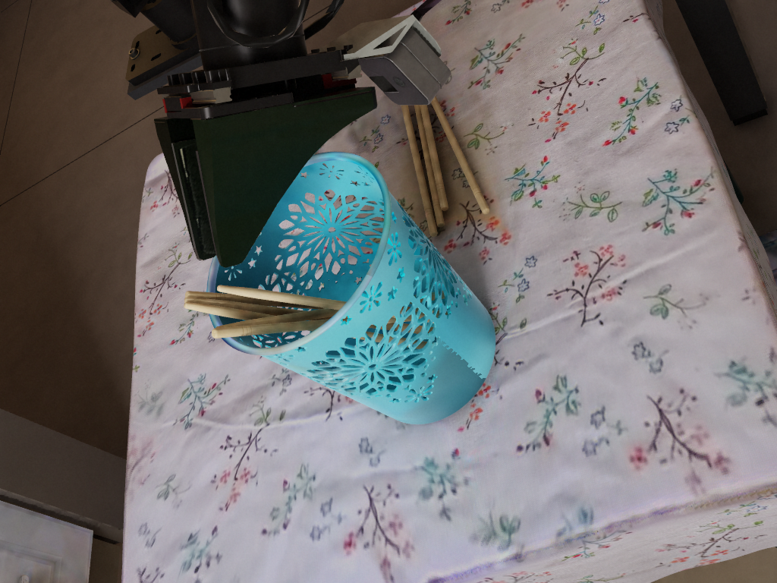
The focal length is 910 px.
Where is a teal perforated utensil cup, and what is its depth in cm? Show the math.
Position in the image: (401, 263)
Edges: (298, 373), (428, 239)
Apparent size = √((428 − 298)² + (373 − 239)²) = 187 px
Actual size ≈ 10.8 cm
Depth = focal length × actual size / apparent size = 910 × 10.8 / 187 = 52.6 cm
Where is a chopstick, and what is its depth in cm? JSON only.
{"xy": [439, 183], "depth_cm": 69.1}
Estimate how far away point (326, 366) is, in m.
0.515
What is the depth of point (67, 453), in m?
1.240
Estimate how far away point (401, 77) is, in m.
0.518
